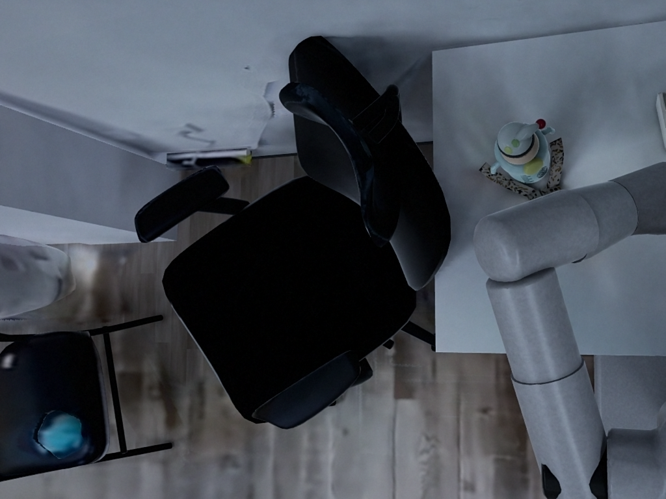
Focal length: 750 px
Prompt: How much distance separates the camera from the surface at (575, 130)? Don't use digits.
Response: One hundred thirty-nine centimetres.

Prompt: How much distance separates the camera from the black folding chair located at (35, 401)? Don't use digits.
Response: Two hundred twenty-one centimetres.

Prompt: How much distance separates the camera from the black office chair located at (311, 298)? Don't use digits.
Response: One hundred eighty-nine centimetres.

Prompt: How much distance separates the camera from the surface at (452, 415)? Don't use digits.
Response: Two hundred seventeen centimetres.

